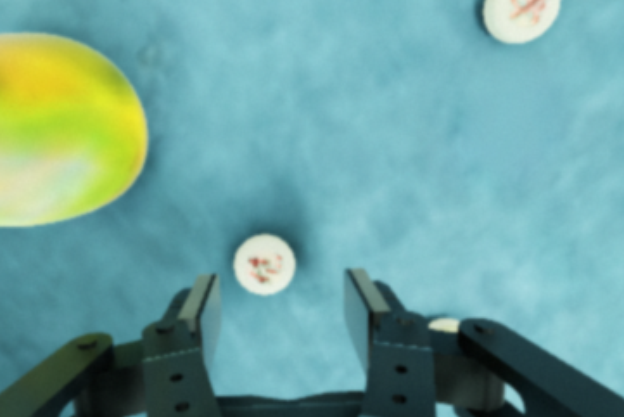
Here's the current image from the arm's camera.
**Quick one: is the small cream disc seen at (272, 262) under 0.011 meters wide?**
Nope

